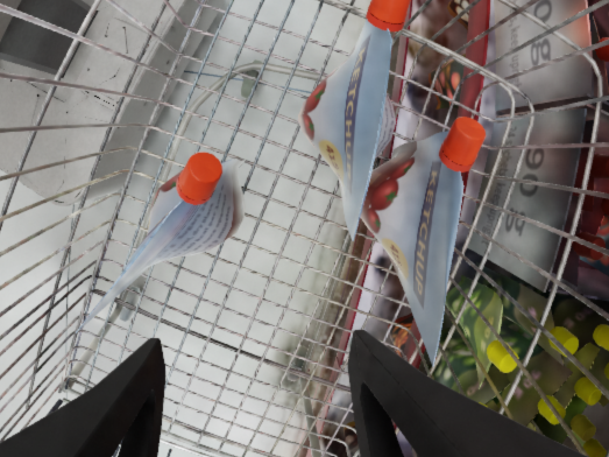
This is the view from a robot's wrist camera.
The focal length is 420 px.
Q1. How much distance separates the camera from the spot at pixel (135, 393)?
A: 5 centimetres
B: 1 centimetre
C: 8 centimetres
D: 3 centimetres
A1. C

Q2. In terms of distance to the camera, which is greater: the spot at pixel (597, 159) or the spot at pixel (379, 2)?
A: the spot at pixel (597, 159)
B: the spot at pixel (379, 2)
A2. A

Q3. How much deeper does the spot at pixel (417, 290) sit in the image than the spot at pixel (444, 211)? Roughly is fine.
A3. 4 centimetres

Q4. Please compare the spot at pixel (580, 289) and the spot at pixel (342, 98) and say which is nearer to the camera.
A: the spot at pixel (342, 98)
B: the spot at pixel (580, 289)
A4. A

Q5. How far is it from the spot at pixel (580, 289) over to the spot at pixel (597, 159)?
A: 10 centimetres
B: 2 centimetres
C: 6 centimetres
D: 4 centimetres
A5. A

